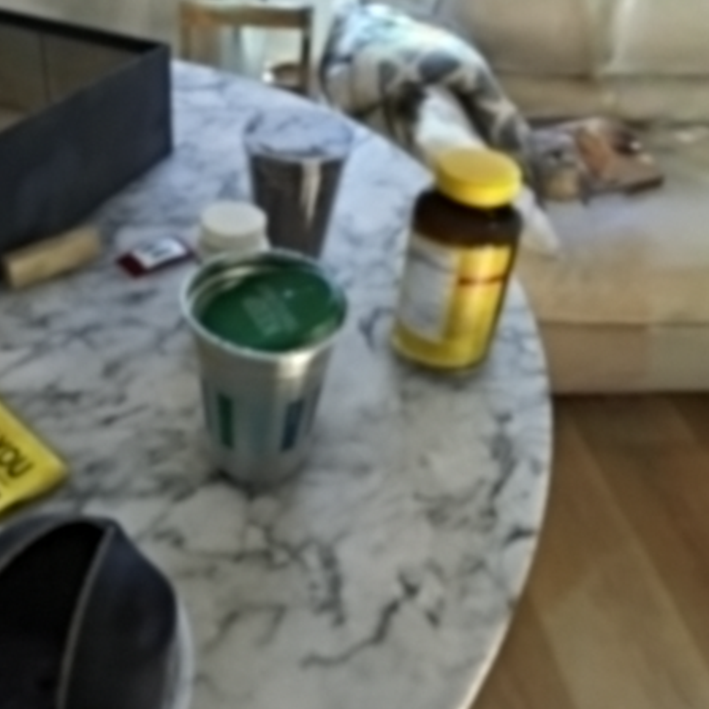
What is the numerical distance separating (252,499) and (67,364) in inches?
6.87

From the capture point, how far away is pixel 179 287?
64.9cm

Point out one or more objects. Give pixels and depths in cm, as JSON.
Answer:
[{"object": "brown bottle", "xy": [459, 285], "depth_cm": 54.5}, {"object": "open box", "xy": [76, 116], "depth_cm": 63.8}]

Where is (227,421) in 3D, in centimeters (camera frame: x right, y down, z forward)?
(-7.5, 3.6, 47.3)

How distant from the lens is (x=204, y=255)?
1.839ft

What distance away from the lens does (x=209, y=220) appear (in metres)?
0.555

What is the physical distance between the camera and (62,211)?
67.1 centimetres

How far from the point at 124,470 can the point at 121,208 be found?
1.013ft

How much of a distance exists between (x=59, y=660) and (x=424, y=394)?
31.0 centimetres

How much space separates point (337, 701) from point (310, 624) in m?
0.042

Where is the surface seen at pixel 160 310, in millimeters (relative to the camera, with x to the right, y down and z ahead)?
(-152, -37, 624)

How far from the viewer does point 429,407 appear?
0.579m

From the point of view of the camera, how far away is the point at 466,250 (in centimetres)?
52.7

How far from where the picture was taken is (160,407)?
0.550 metres

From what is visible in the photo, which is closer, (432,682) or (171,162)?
(432,682)

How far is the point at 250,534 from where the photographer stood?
0.485 meters

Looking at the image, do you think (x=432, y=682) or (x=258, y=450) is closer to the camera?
(x=432, y=682)
